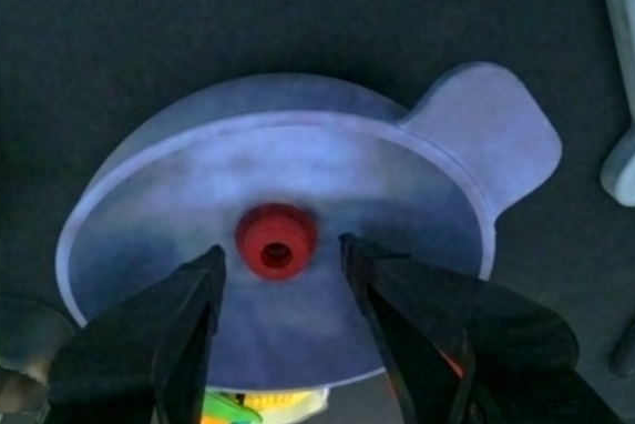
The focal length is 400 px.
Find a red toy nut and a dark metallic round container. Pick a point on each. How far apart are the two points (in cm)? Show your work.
Red toy nut: at (298, 251), depth ≈ 15.2 cm
Dark metallic round container: at (2, 350), depth ≈ 17.6 cm
Offset in the image plane ≈ 13.7 cm
Depth offset = 17.6 − 15.2 = 2.4 cm
Distance = √(offset in the image plane² + depth offset²) = √(13.7² + 2.4²) = 13.9 cm
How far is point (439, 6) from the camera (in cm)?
11.4
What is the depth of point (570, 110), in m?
0.137
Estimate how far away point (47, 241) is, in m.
0.171
